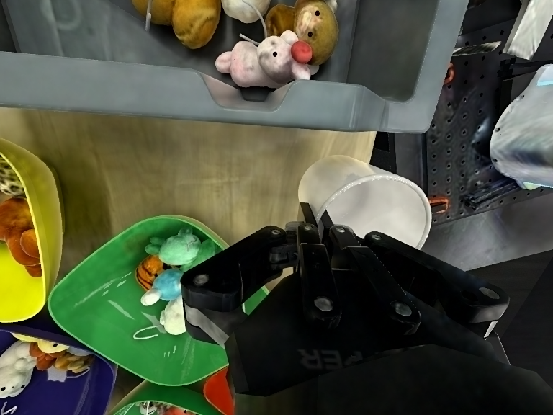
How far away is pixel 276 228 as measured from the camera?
0.123 meters

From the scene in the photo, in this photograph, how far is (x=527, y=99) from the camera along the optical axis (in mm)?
317

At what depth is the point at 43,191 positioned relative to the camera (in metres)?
0.201

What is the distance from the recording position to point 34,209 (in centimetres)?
18.8

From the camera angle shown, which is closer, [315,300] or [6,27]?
[315,300]

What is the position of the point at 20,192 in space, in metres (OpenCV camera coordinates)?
(-0.259, -0.015, 0.229)

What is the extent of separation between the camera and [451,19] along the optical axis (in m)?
0.125

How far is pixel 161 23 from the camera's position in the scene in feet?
0.606

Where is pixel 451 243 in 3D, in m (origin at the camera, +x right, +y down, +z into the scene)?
(0.365, 0.076, 0.472)

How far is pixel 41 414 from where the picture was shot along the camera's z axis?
0.315 m

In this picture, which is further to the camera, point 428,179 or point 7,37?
point 428,179

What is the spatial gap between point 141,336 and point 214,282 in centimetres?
28.9

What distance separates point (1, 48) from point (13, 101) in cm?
19.6

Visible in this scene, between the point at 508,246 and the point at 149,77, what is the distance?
690 mm

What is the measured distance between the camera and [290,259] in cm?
12.3

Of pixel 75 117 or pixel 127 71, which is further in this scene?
pixel 75 117

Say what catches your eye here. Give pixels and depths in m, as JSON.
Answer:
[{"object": "pink plush animal", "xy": [254, 65], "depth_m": 0.192}]

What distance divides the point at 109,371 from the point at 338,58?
50.6 centimetres
